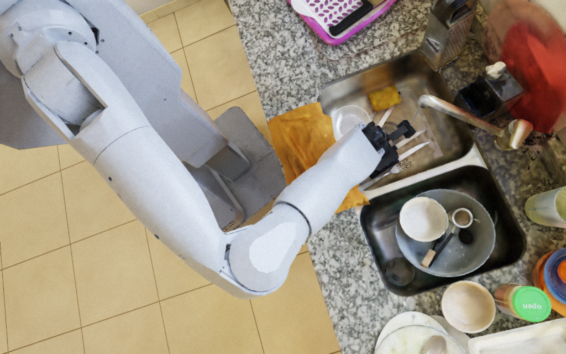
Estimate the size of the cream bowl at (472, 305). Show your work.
Physical size: about 10.6 cm
Opposite edges: (468, 280), (468, 332)
Size in the image = 332 - 280 = 52 px
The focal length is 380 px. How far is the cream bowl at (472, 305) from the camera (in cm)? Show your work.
Depth = focal length * physical size / size in the image = 380 * 10.6 / 52 = 77.5 cm
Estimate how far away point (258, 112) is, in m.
2.061
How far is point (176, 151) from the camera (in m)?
1.210
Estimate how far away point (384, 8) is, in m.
1.028
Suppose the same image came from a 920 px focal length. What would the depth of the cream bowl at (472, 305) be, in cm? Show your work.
Depth = focal length * physical size / size in the image = 920 * 10.6 / 52 = 187.5 cm
